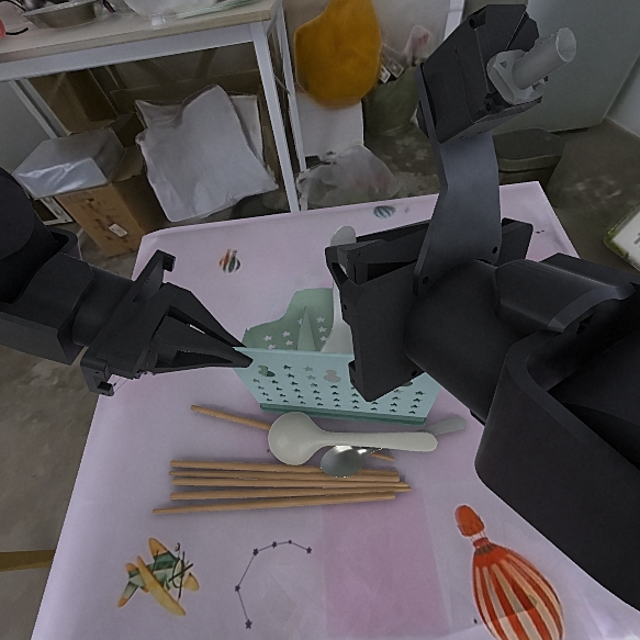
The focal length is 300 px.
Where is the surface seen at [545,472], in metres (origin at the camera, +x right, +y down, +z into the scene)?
(0.060, 0.040, 0.080)

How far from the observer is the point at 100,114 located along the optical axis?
1.311m

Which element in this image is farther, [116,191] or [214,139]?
[214,139]

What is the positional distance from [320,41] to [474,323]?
182.7 cm

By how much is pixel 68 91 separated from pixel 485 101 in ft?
6.073

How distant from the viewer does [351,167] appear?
1.315 m

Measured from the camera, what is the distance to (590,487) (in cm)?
7.0

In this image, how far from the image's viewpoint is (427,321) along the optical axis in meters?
0.120

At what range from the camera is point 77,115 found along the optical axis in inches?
51.86

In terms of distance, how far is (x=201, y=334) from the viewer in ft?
0.733

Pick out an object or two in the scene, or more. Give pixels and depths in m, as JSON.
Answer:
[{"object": "yellow plastic bag", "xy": [354, 29], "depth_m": 1.332}, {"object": "chopstick", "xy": [374, 476], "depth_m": 0.302}, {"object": "desk", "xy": [115, 47], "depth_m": 0.717}, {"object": "white sack", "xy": [199, 149], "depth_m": 1.289}]

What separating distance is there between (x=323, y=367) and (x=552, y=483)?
0.179 metres

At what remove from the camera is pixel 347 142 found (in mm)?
1630

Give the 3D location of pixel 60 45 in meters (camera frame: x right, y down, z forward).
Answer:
(-0.593, -0.631, 0.664)

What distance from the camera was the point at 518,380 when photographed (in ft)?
0.255

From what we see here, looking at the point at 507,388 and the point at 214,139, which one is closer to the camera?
the point at 507,388

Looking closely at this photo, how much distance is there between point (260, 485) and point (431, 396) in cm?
19.5

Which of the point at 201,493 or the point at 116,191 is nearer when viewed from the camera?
the point at 201,493
